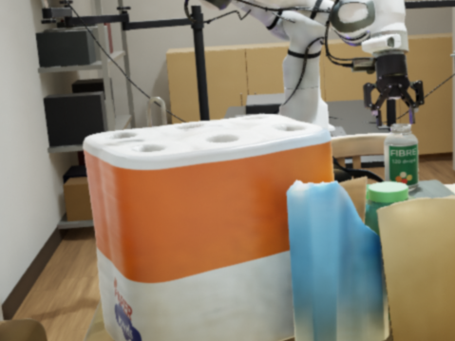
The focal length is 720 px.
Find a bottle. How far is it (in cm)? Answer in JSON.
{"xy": [399, 146], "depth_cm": 169.2}
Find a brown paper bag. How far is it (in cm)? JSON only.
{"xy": [441, 240], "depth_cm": 94.8}
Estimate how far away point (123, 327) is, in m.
0.99
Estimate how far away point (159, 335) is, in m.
0.94
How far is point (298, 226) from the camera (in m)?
0.94
